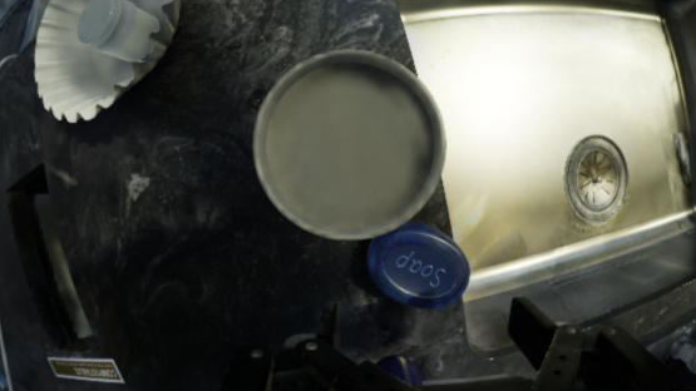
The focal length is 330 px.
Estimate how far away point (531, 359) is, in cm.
12.4
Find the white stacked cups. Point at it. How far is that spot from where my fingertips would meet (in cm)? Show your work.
Where the fingertips would meet: pixel (423, 306), depth ≈ 16.6 cm
White stacked cups: pixel (365, 112), depth ≈ 9.8 cm
Forward = object depth - fingertip depth = 9.8 - 16.6 = -6.8 cm
Right of the fingertips ≈ -3.1 cm
Down from the fingertips ≈ -7.8 cm
Straight-line distance = √(forward² + right² + down²) = √((-6.8)² + (-3.1)² + (-7.8)²) = 10.8 cm
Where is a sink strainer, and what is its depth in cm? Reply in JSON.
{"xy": [600, 174], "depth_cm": 37.9}
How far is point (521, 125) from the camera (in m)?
0.365
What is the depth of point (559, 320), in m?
0.286
